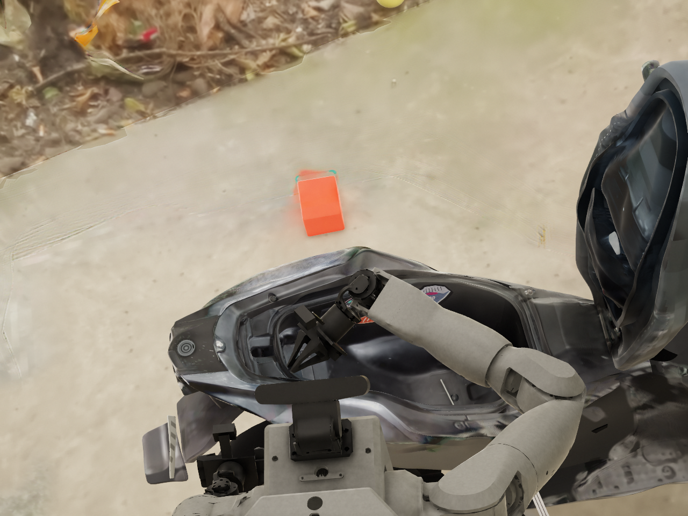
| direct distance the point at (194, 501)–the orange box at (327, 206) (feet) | 6 |
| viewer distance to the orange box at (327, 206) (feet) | 14 |
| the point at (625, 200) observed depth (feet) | 9 |
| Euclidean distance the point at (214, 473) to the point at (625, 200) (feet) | 3 |
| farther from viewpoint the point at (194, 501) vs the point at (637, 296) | point at (637, 296) |
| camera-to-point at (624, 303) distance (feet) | 9 |
